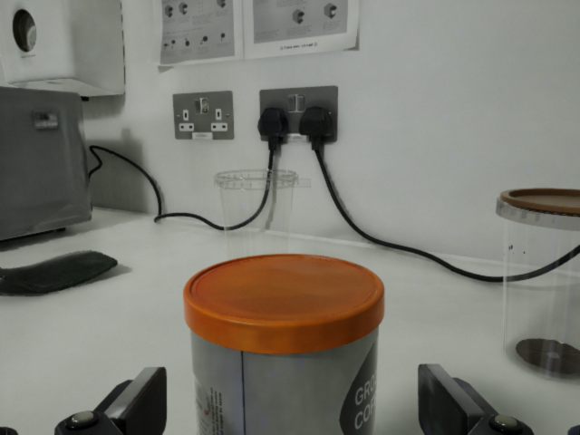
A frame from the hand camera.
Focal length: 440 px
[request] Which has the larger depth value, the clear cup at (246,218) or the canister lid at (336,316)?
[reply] the clear cup
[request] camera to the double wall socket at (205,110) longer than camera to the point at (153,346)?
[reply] yes
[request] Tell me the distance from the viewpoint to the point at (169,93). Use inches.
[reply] about 34 inches
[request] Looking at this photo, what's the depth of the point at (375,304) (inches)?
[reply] about 6 inches
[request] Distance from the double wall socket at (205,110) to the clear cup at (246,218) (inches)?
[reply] about 15 inches
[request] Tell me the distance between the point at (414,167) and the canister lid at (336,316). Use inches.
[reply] about 21 inches
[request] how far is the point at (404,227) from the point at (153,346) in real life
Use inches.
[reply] about 16 inches
